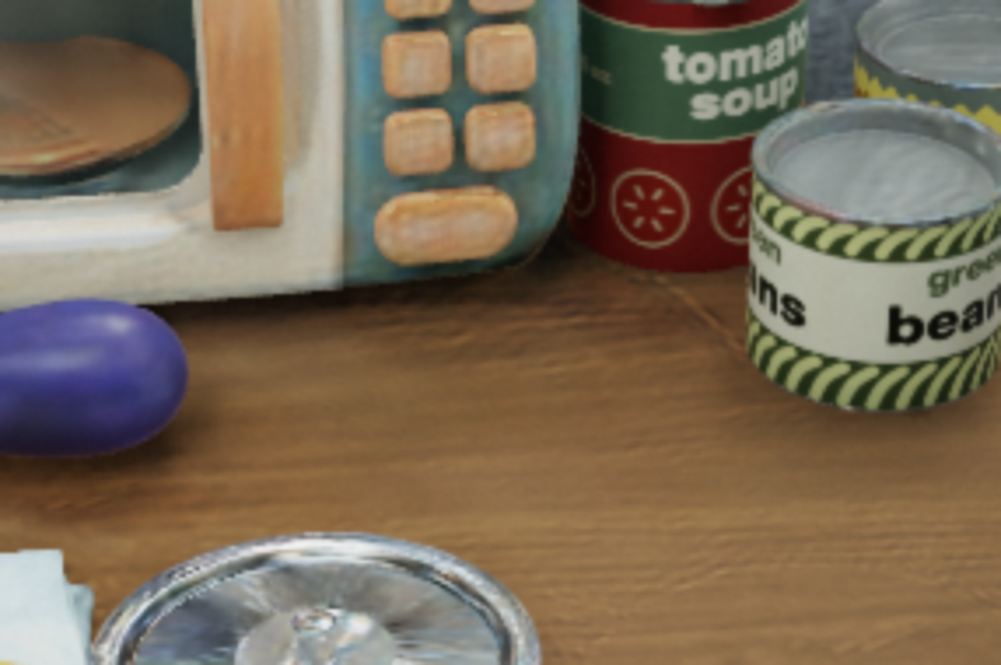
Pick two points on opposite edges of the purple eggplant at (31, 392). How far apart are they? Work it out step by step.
Actual size: about 3.7 cm
Edges: (31, 304), (31, 457)
Size in the image = 457 - 304 = 153 px
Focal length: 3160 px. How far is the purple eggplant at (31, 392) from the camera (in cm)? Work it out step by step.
Distance from the camera = focal length * actual size / size in the image = 3160 * 3.7 / 153 = 76.4 cm
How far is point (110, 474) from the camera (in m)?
0.773
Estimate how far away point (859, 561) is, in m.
0.743
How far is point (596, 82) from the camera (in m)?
0.851
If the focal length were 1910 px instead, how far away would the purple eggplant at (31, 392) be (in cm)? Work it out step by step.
Distance from the camera = focal length * actual size / size in the image = 1910 * 3.7 / 153 = 46.2 cm
